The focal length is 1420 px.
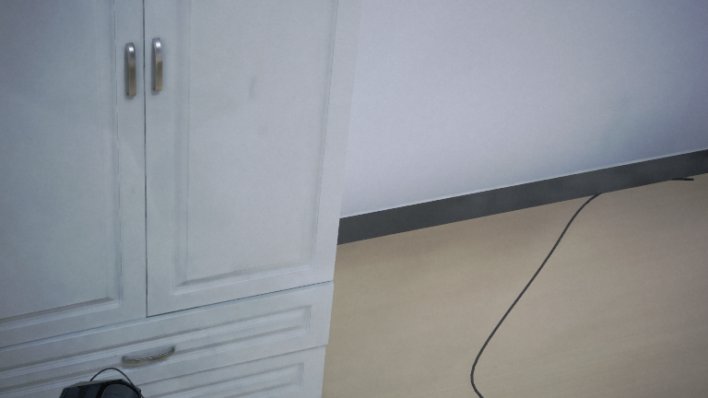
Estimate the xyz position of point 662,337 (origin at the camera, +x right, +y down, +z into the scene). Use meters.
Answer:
(0.775, 0.349, 3.560)

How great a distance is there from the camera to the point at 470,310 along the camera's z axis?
3576 millimetres

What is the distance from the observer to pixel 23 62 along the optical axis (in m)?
2.342

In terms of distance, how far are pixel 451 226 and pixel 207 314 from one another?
1106mm

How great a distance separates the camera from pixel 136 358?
288.4cm

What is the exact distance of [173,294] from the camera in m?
2.820

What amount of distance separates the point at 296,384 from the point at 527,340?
674 mm

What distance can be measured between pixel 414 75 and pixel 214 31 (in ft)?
3.534

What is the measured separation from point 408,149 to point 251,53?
3.786 ft

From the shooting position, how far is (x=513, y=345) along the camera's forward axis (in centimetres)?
349.2

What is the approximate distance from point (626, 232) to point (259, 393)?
1255mm

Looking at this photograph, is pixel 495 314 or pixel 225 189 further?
pixel 495 314

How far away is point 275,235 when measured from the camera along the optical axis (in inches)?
110.80

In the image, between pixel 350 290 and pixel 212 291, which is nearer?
pixel 212 291

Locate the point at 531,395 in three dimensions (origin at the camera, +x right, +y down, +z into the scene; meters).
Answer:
(0.422, 0.468, 3.370)

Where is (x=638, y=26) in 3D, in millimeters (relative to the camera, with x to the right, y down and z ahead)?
(727, -442, 3623)

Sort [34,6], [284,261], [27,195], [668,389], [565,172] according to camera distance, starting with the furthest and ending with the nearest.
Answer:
[565,172] > [668,389] > [284,261] > [27,195] > [34,6]

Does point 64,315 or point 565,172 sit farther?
point 565,172

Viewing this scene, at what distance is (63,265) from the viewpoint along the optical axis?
2664mm

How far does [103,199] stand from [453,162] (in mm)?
1312

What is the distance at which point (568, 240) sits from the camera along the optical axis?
12.511ft

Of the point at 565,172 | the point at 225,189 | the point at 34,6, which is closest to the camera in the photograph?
the point at 34,6

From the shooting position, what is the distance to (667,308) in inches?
143.48
